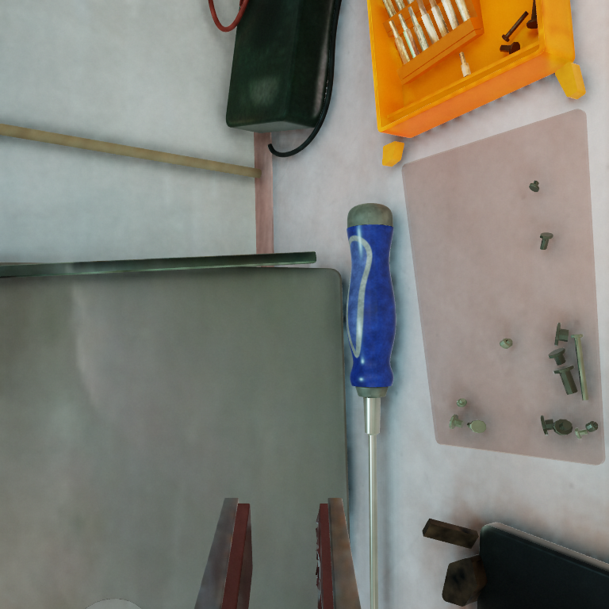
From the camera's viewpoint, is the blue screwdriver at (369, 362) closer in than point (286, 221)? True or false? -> true
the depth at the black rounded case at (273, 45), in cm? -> It's about 35.0 centimeters away.
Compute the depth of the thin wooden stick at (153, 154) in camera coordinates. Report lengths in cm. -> 36.6 centimeters from the camera.
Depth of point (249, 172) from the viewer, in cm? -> 40.3 centimeters or so.
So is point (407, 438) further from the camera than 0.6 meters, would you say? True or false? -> false
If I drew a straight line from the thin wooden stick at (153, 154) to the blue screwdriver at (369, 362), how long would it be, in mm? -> Best guess: 188 millimeters.
